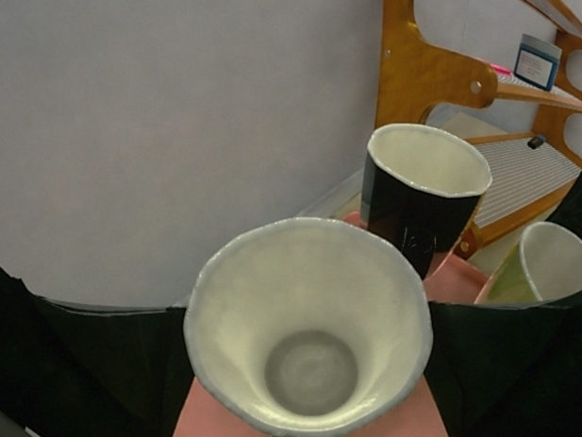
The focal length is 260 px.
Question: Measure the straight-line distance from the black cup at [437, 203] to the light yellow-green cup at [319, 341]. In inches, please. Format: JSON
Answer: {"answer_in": 4.7}

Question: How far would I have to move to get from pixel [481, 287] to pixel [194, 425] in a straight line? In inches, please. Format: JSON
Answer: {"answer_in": 10.3}

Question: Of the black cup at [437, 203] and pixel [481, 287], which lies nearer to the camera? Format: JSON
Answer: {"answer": "black cup at [437, 203]"}

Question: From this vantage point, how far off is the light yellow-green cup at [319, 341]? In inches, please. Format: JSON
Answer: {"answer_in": 6.7}

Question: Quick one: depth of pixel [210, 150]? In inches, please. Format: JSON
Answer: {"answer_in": 7.2}

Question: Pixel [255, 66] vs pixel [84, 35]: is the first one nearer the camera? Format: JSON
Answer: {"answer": false}

